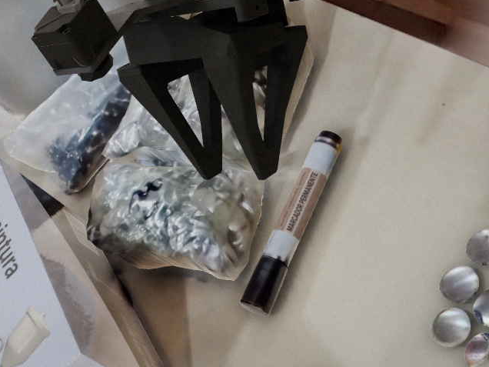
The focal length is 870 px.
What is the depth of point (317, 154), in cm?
56.0
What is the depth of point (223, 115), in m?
0.581
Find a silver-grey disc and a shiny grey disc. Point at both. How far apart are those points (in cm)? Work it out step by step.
Silver-grey disc: pixel (451, 319), depth: about 45.4 cm
Shiny grey disc: pixel (480, 251), depth: about 46.5 cm
Offset in the image plane: about 4.0 cm
Depth offset = 46.5 - 45.4 = 1.1 cm
Total distance = sqrt(offset in the image plane^2 + depth offset^2) = sqrt(4.0^2 + 1.1^2) = 4.1 cm
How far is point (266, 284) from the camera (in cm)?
52.9
